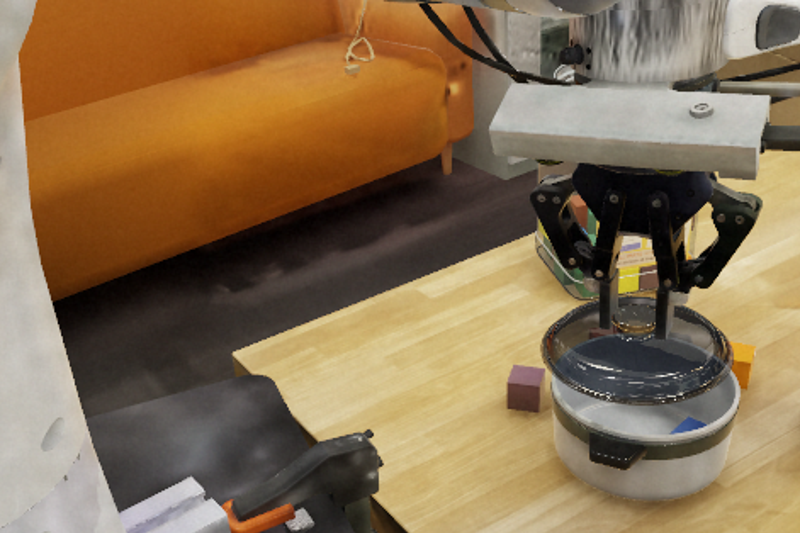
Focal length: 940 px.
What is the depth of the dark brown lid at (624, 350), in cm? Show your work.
Physical size ≈ 12.5 cm
Opposite edges: (540, 350), (733, 350)
Size in pixels = 733 - 540 = 193 px
Depth = focal length × physical size / size in pixels = 940 × 12.5 / 193 = 60.9 cm
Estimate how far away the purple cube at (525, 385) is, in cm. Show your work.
Physical size ≈ 3.4 cm
Opposite edges: (525, 366), (525, 410)
Size in pixels = 410 - 366 = 44 px
Depth = focal length × physical size / size in pixels = 940 × 3.4 / 44 = 72.6 cm
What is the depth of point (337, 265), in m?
2.549
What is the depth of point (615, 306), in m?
0.639
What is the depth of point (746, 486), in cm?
64.4
